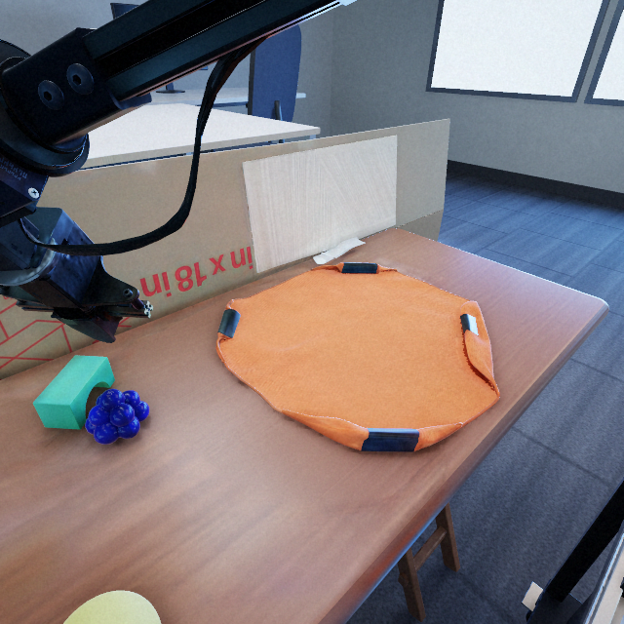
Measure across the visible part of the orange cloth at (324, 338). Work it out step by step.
Real size ≈ 30.6 cm
Edge pixels: (231, 301), (492, 406)
Size in pixels = sqrt((492 - 231)^2 + (406 - 301)^2) = 281 px
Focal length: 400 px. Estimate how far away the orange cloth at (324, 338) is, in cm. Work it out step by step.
Distance from the camera = focal length * real size / size in pixels = 400 * 30.6 / 281 = 43.6 cm
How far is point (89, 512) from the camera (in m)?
0.268
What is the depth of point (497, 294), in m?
0.522
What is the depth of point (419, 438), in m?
0.309
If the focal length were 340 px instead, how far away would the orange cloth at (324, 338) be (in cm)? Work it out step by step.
Distance from the camera = focal length * real size / size in pixels = 340 * 30.6 / 281 = 37.0 cm
